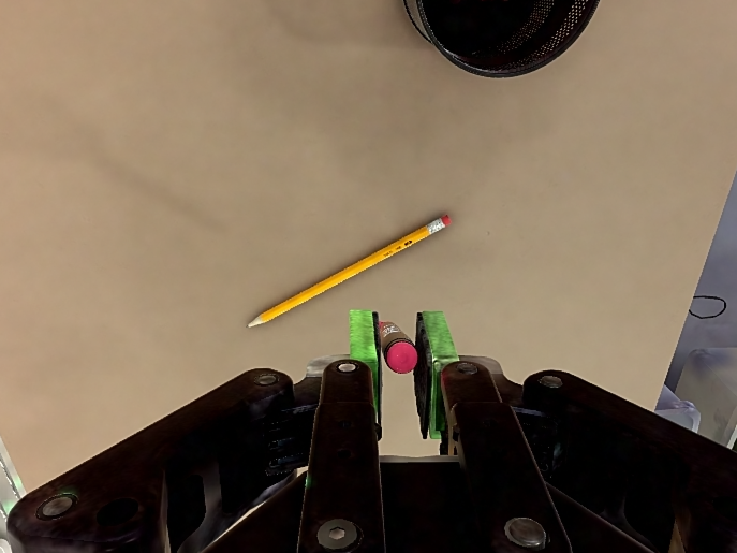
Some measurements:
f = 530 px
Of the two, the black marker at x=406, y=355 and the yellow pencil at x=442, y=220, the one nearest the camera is the black marker.
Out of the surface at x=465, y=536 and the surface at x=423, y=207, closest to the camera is the surface at x=465, y=536.
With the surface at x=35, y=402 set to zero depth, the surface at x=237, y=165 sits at -0.105 m.
